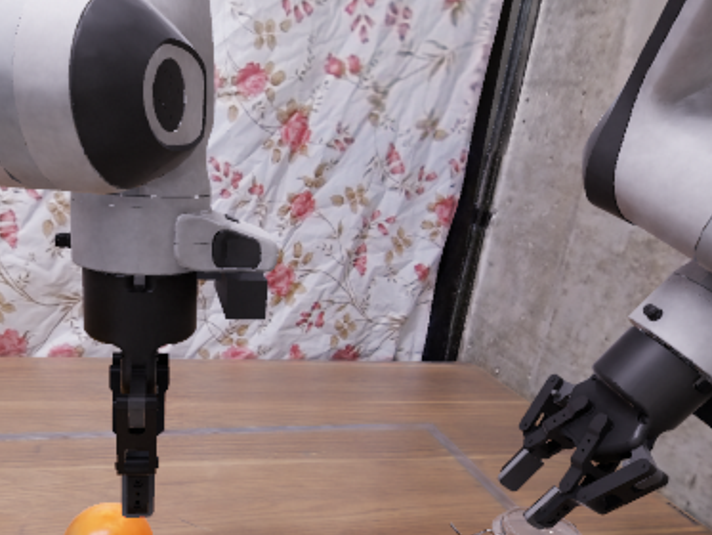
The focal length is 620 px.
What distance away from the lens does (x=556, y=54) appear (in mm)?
1132

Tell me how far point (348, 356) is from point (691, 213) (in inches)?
31.48

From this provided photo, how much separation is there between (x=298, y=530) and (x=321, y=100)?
2.241 ft

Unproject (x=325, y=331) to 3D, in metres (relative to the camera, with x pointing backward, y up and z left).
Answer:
(-1.139, -0.119, 0.060)

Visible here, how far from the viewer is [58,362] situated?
937 millimetres

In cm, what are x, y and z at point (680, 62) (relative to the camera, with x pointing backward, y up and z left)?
(-41.9, 12.0, -19.0)

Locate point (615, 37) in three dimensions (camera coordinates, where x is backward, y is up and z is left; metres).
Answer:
(-1.011, 0.330, -0.369)

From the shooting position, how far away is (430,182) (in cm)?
116.0

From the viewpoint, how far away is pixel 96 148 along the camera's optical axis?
0.26 meters

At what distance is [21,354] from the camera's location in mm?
940

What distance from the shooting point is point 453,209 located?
1179 mm

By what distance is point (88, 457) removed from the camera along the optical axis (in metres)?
0.69

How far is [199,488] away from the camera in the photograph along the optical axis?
666mm

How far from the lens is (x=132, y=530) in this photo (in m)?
0.48

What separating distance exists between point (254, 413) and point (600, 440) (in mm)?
502

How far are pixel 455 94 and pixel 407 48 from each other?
11.9 cm

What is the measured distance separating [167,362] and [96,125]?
210 millimetres

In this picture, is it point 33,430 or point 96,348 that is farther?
point 96,348

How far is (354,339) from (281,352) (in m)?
0.14
